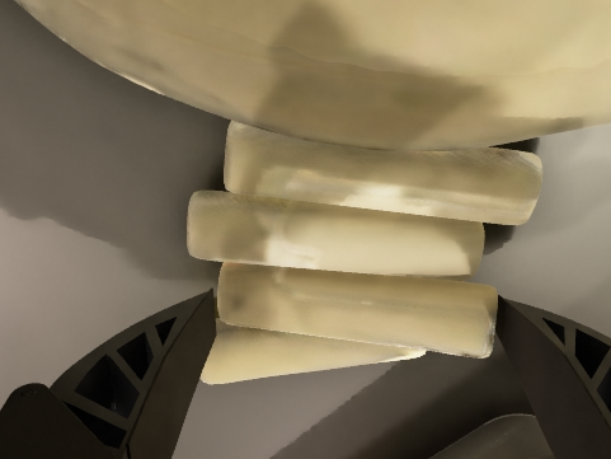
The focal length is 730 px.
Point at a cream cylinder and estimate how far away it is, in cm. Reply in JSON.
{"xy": [344, 314], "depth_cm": 20.2}
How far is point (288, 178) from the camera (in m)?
0.184
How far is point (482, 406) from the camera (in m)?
0.257
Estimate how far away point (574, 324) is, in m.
0.183
